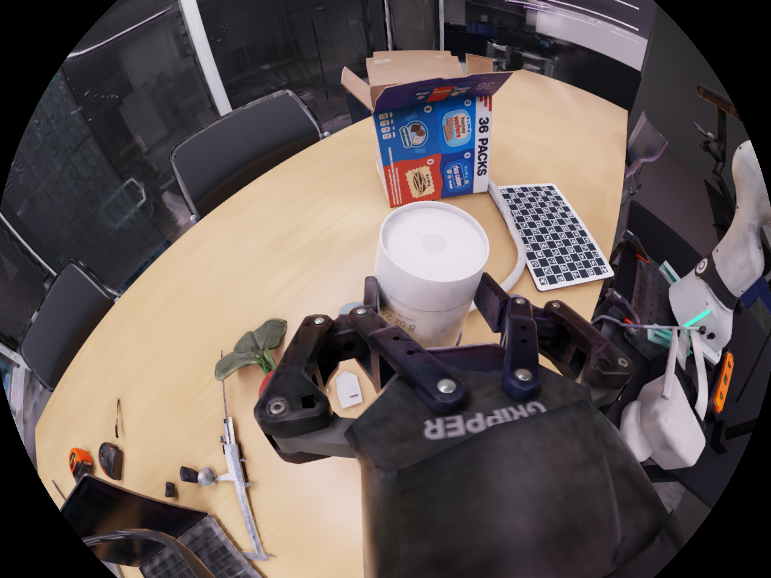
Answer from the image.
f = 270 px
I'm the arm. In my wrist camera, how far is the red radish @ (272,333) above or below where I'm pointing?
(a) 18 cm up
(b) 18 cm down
(b) 18 cm down
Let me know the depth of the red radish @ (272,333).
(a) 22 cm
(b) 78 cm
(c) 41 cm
(c) 41 cm
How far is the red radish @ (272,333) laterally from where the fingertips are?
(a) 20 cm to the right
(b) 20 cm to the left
(b) 20 cm to the left
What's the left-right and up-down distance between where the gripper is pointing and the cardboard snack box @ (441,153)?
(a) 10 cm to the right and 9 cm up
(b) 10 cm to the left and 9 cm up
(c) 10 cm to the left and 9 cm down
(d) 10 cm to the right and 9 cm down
(a) 10 cm to the right and 9 cm up
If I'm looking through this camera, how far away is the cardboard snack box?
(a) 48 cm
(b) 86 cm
(a) 48 cm
